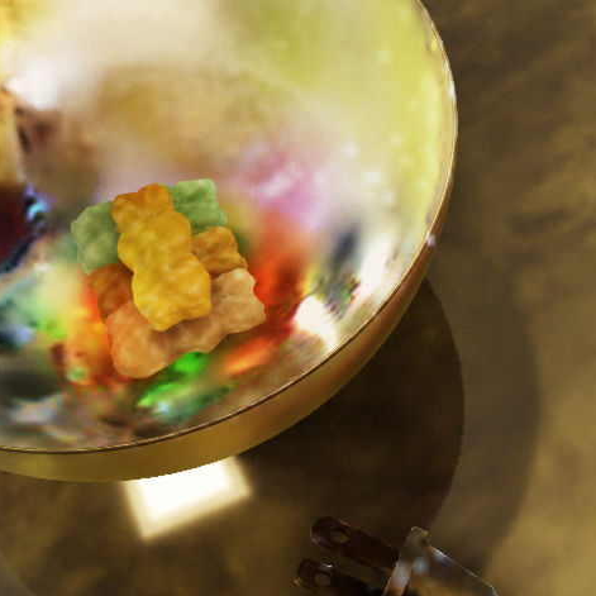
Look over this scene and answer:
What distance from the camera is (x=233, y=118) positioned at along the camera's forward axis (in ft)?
0.98

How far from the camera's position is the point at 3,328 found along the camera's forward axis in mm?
283

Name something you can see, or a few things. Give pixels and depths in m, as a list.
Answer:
- peach gummy sweet (128, 349): 0.274 m
- yellow-orange gummy sweet (160, 249): 0.276 m
- power cord (428, 583): 0.239 m

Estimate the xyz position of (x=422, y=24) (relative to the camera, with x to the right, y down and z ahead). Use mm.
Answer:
(23, -50, 251)

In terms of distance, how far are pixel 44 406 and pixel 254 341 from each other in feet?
0.14

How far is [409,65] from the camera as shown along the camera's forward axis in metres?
0.26

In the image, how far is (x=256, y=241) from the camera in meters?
0.29

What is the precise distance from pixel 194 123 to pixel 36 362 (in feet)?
0.20

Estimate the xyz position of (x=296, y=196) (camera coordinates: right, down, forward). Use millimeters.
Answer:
(0, -21, 292)

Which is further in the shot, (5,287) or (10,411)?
(5,287)

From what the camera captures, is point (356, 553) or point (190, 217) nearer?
point (356, 553)

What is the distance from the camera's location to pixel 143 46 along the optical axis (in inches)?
11.69

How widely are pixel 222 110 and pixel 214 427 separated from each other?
0.10 metres

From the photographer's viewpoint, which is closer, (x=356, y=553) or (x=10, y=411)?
(x=356, y=553)

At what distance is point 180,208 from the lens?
28.8 centimetres

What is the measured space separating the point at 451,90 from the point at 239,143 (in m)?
0.07

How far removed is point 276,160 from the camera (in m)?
0.29

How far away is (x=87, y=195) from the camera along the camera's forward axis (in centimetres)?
30.1
